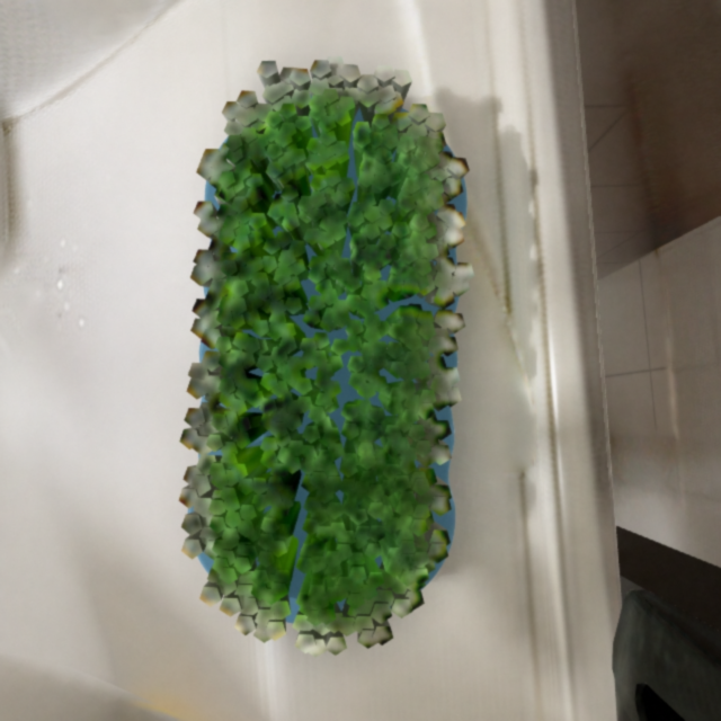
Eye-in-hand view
- camera to pixel x=393, y=544 distance pls
[a] 13.6 centimetres [b] 23.5 centimetres [c] 40.7 centimetres [d] 7.9 centimetres
- [a] 13.6 centimetres
- What's the camera depth reading for pixel x=258, y=131?
[a] 9.4 centimetres [b] 13.9 centimetres
- [b] 13.9 centimetres
- Camera-to-pixel x=274, y=376 range?
[a] 9.3 centimetres [b] 19.3 centimetres [c] 13.4 centimetres [d] 27.8 centimetres
- [c] 13.4 centimetres
- How far back from the lens is pixel x=357, y=166?
[a] 32.3 centimetres [b] 6.8 centimetres [c] 14.8 centimetres [d] 70.5 centimetres
- [c] 14.8 centimetres
- Next, the distance between pixel x=391, y=407 and pixel x=393, y=544.
[a] 1.8 centimetres [b] 2.9 centimetres [c] 4.6 centimetres [d] 1.1 centimetres
- [b] 2.9 centimetres
- What distance separates pixel x=210, y=436 from the camera?
[a] 13.5 centimetres [b] 23.2 centimetres
- [a] 13.5 centimetres
- What's the depth to pixel x=444, y=185?
[a] 13.9 centimetres [b] 21.0 centimetres
- [a] 13.9 centimetres
